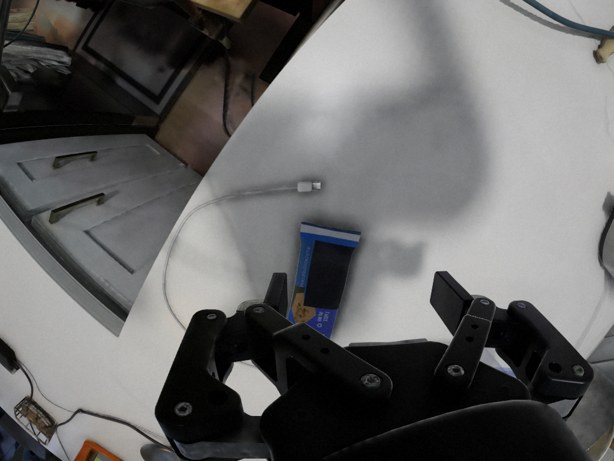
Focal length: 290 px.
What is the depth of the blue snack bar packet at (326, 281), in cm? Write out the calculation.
Actual size ≈ 4.4 cm
Edge pixels: (295, 276), (345, 285)
Apparent size = √((345 - 295)² + (285 - 276)²) = 51 px
Depth = focal length · actual size / apparent size = 290 · 4.4 / 51 = 25.0 cm
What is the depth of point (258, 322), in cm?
10.3
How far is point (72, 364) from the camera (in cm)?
32.4
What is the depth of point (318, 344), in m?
0.09
